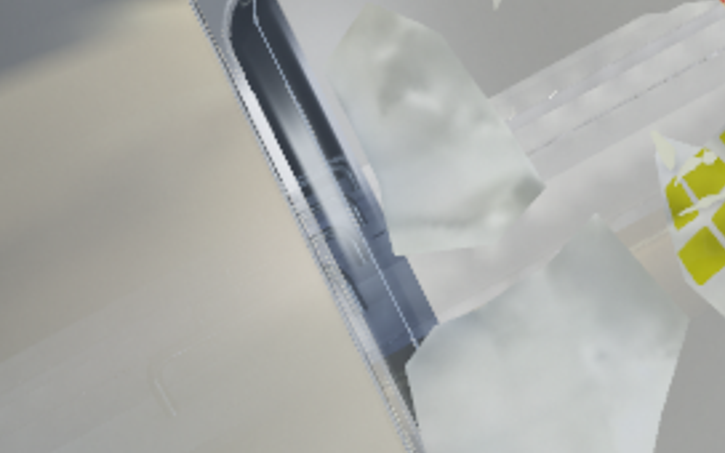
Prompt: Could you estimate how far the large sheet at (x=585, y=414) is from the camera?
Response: About 380 mm

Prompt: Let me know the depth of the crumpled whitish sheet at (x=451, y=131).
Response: About 391 mm

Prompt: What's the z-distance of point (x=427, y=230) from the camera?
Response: About 389 mm

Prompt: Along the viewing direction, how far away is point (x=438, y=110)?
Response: About 391 mm

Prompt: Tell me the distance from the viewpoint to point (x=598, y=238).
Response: About 371 mm

